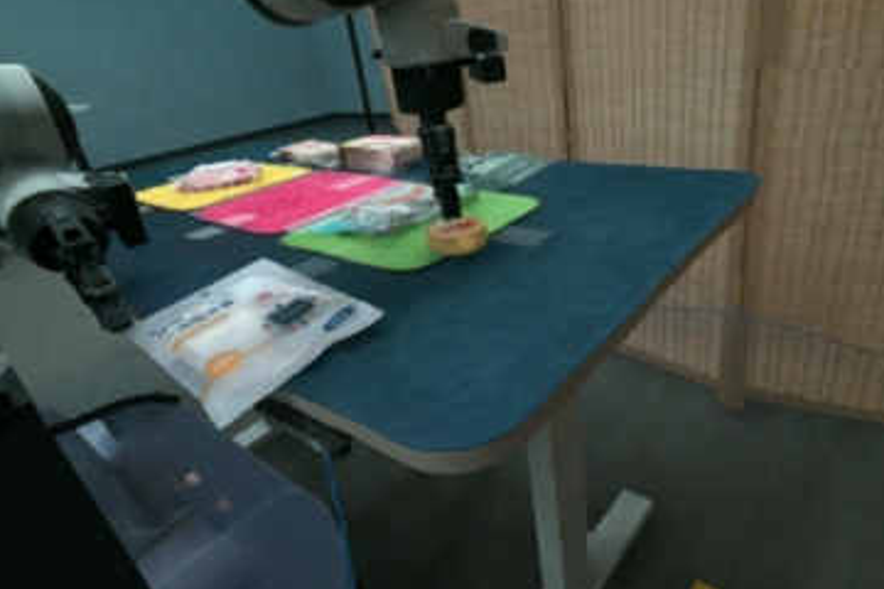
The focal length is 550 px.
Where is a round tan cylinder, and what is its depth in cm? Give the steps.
Pixel: (438, 231)
Opposite edges: (424, 235), (488, 235)
Apparent size = 488 - 424 = 64 px
True size: about 7.6 cm
Depth = focal length * true size / apparent size = 550 * 7.6 / 64 = 65.3 cm
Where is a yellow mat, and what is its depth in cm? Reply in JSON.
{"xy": [290, 173], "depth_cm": 117.6}
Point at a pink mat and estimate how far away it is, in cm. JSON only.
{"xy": [327, 185], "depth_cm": 104.6}
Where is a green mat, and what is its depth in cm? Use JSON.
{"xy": [408, 256], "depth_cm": 68.0}
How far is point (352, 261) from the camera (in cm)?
68.4
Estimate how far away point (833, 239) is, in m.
1.172
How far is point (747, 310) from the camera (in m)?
1.324
